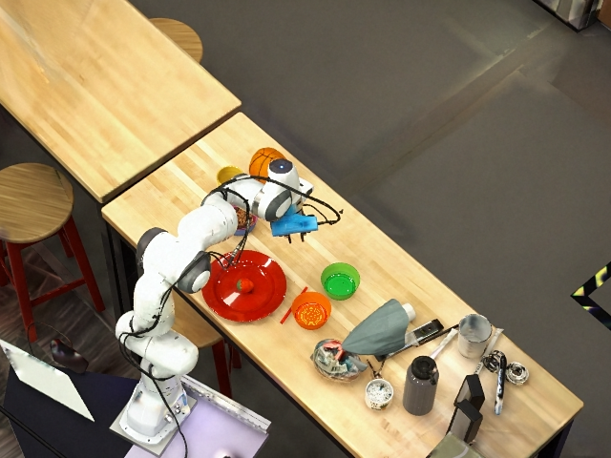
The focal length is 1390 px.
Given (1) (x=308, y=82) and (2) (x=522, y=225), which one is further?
(1) (x=308, y=82)

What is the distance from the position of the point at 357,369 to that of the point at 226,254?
57.9 centimetres

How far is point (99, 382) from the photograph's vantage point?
424.2cm

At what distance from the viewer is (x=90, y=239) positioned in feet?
17.953

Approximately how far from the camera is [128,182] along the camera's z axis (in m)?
4.483

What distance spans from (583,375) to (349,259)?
1.364 metres

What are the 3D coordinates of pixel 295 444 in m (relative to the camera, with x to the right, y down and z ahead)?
(-0.036, 0.777, 5.008)

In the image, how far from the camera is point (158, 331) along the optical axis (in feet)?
12.380

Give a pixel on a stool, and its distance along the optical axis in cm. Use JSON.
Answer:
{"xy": [19, 198], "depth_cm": 480.2}

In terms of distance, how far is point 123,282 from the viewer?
473.2 cm

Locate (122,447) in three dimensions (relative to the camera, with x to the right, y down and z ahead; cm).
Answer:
(-54.3, 64.8, 412.2)

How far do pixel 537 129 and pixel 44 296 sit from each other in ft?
7.258

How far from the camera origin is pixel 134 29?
15.862 ft

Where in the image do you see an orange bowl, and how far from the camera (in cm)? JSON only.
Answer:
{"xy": [312, 316], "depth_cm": 418.5}

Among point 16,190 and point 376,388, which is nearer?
point 376,388

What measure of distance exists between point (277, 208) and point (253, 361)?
1.750 ft

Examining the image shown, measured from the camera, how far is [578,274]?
5.477 m

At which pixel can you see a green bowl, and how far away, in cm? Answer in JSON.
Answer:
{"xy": [344, 283], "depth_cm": 425.4}

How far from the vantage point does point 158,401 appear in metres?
4.062

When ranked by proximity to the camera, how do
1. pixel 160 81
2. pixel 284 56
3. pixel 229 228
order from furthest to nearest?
pixel 284 56, pixel 160 81, pixel 229 228
